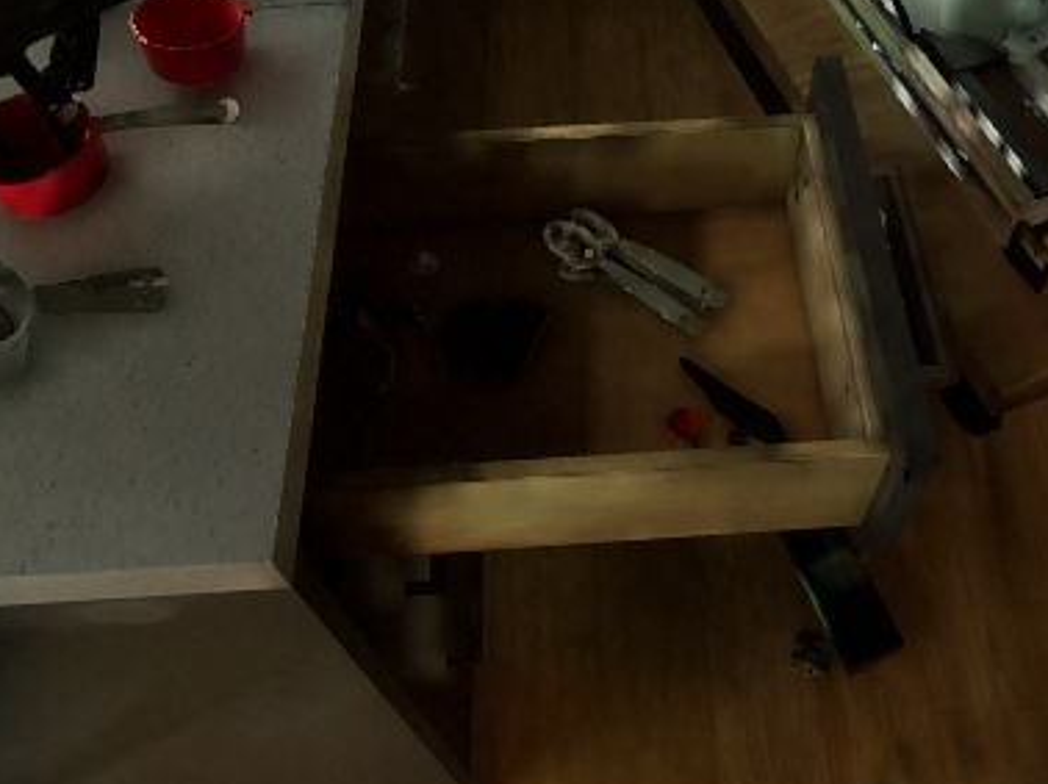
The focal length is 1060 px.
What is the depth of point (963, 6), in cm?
77.6
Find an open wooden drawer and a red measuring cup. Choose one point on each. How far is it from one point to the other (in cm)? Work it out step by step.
Open wooden drawer: pixel (833, 270), depth ~ 67.4 cm
Red measuring cup: pixel (176, 40), depth ~ 68.9 cm
Offset across the image ~ 45.1 cm
Depth offset = 68.9 - 67.4 = 1.5 cm
Distance = sqrt(offset across the image**2 + depth offset**2) = sqrt(45.1**2 + 1.5**2) = 45.1 cm
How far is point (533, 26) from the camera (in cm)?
203.9
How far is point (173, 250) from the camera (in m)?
0.60
